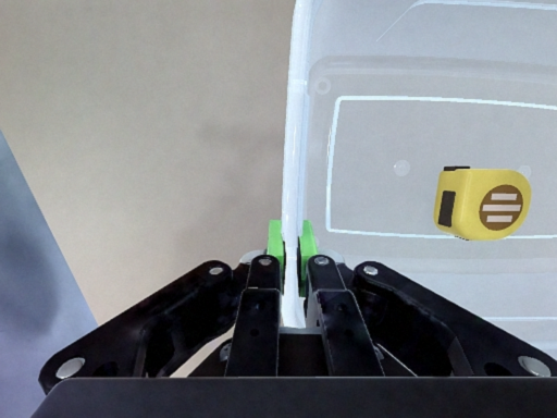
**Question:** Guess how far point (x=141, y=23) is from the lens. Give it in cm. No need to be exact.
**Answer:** 20 cm

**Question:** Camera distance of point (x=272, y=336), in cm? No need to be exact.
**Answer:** 7 cm

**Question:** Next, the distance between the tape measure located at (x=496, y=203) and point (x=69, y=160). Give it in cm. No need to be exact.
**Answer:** 34 cm

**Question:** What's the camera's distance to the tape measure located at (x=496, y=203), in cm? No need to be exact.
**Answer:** 20 cm

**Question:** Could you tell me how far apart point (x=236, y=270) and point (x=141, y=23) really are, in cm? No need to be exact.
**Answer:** 21 cm

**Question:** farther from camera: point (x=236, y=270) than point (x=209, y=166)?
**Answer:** no

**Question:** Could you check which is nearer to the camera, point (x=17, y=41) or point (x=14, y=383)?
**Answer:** point (x=17, y=41)

